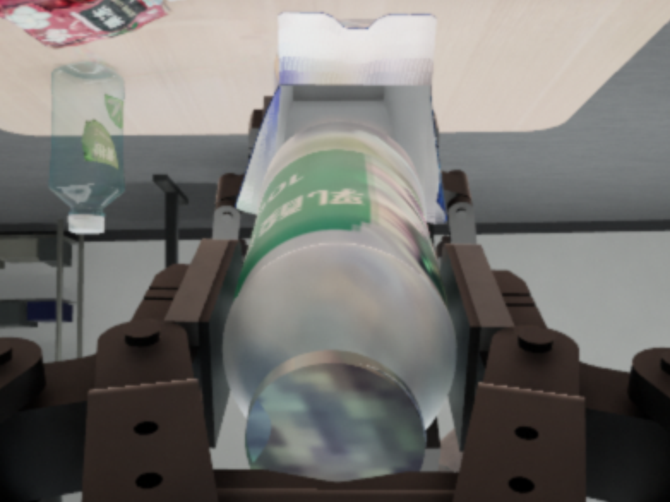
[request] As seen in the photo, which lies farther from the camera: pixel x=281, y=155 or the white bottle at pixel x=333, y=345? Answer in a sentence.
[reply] Between pixel x=281, y=155 and the white bottle at pixel x=333, y=345, the more distant from the lens is pixel x=281, y=155.
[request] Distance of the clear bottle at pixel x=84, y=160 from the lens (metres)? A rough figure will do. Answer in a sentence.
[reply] In camera coordinates, the clear bottle at pixel x=84, y=160 has a depth of 0.80 m.
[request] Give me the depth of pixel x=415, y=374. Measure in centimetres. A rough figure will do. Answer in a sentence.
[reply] Pixel x=415, y=374 has a depth from the camera of 12 cm.
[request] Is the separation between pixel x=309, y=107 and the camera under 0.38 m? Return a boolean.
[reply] false
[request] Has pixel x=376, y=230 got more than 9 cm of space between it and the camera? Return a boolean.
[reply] true
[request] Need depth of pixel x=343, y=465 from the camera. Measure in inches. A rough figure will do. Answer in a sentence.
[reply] Pixel x=343, y=465 is at a depth of 5 in.
